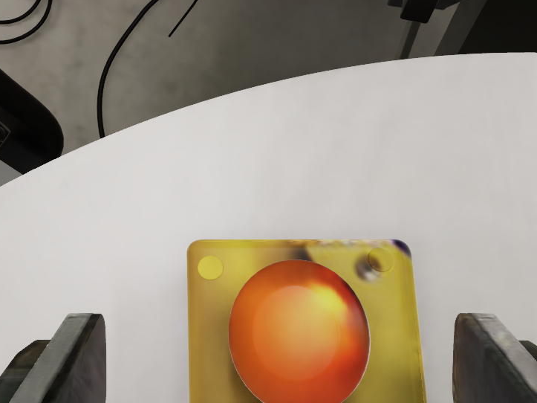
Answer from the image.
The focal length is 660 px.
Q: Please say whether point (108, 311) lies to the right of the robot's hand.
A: no
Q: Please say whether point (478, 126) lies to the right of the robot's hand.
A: yes
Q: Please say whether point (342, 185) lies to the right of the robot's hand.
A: yes
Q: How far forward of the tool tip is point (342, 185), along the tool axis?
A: about 14.0 centimeters
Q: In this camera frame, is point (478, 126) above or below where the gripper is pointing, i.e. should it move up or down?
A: up
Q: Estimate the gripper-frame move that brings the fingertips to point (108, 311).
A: left by 6.3 centimeters, then down by 4.5 centimeters, then forward by 11.8 centimeters
